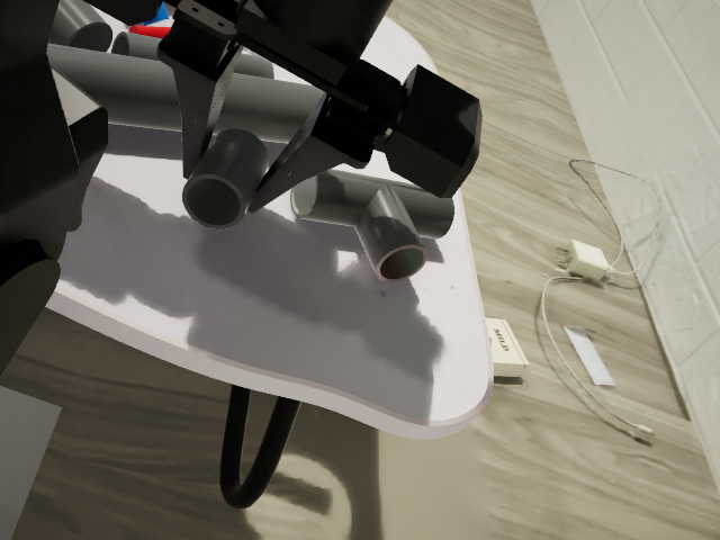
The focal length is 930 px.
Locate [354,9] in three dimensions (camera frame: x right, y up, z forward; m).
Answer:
(-0.002, 0.104, 0.374)

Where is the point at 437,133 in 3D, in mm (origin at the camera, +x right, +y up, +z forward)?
(33, 58, 399)

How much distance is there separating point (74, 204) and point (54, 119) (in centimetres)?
3.3

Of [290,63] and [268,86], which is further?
[268,86]

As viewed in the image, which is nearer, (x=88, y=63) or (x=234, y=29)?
(x=234, y=29)

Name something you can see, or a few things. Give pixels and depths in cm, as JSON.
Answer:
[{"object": "white charger", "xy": [585, 268], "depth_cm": 116.7}, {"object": "short grey coupler", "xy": [237, 170], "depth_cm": 43.8}]

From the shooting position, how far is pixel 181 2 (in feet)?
1.279

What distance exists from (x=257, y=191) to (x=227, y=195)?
1.03 inches

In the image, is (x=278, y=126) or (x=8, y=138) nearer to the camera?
(x=8, y=138)

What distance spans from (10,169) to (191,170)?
24.1cm

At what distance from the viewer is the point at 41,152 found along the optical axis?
0.706ft

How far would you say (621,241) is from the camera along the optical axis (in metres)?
1.267

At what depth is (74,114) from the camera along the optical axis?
22.8 cm

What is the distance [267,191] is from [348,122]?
2.22 inches

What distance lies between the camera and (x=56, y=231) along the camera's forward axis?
0.790ft

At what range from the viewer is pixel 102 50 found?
0.514m

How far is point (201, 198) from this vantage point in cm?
45.4

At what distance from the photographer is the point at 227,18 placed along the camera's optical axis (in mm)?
404
